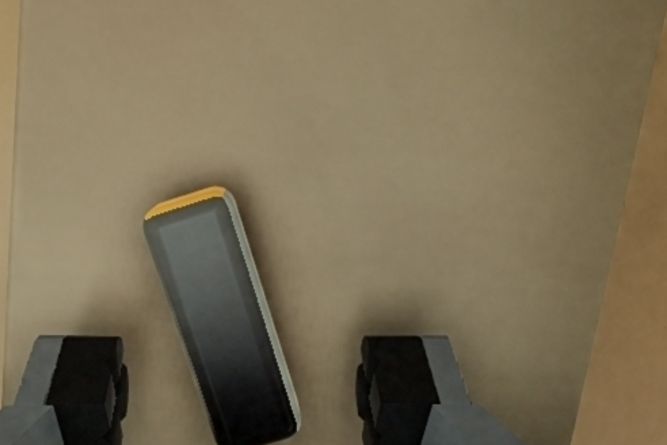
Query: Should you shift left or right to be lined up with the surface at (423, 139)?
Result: right
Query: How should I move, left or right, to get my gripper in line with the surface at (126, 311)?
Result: left
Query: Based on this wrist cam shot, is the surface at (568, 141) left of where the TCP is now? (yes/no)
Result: no
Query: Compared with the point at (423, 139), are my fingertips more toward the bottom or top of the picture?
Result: bottom
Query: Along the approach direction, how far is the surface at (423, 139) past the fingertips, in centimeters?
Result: about 3.6 centimeters
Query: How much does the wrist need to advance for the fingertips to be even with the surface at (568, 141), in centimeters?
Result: about 3.5 centimeters
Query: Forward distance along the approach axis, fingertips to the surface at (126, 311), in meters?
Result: about 0.018 meters
